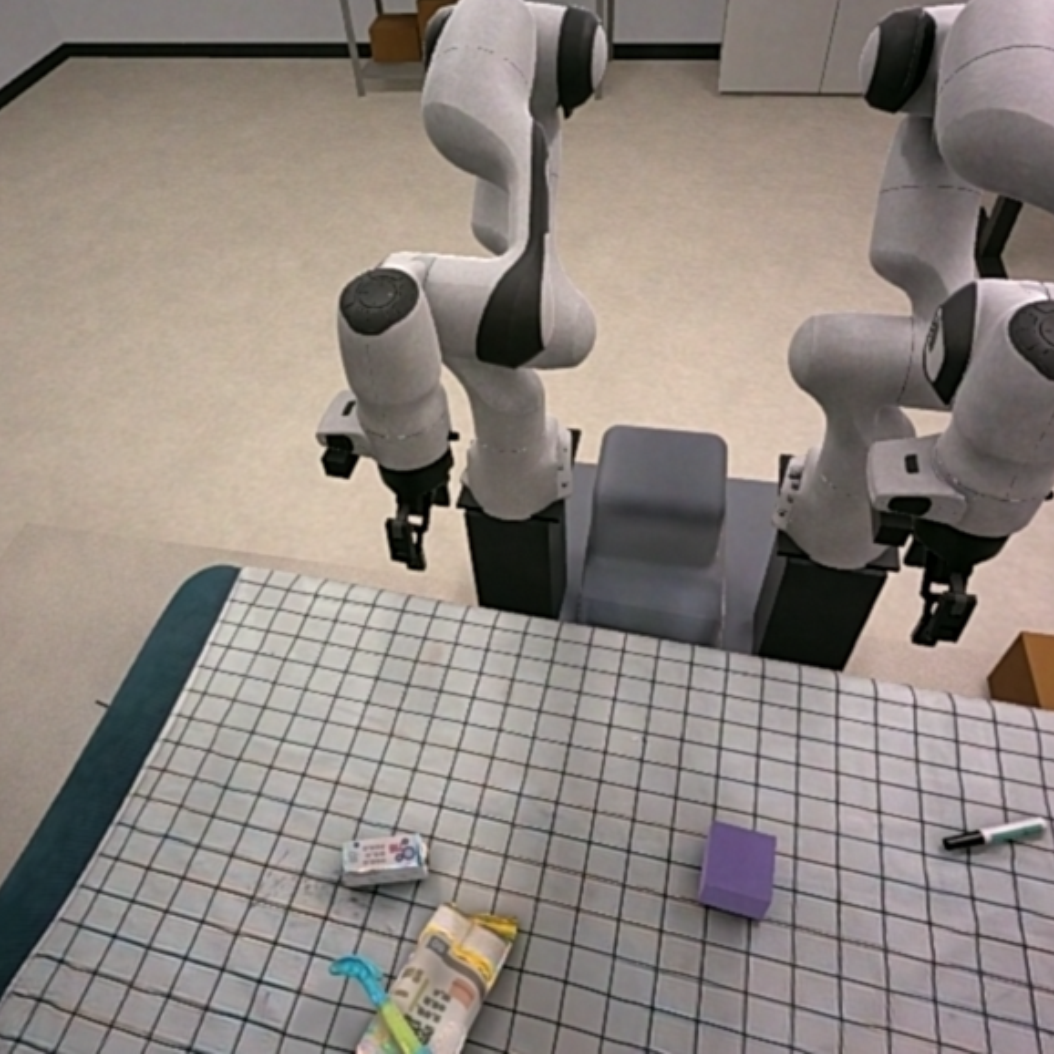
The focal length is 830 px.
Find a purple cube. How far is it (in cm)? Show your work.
Pixel: (743, 872)
Edge pixels: (728, 909), (749, 830)
Size in pixels = sqrt((749 - 728)^2 + (909 - 830)^2) = 82 px
Real size ≈ 8.9 cm
Depth = focal length * real size / size in pixels = 830 * 8.9 / 82 = 90.1 cm
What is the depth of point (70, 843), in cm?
102.7
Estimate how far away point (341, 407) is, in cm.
82.0
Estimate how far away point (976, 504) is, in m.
0.651
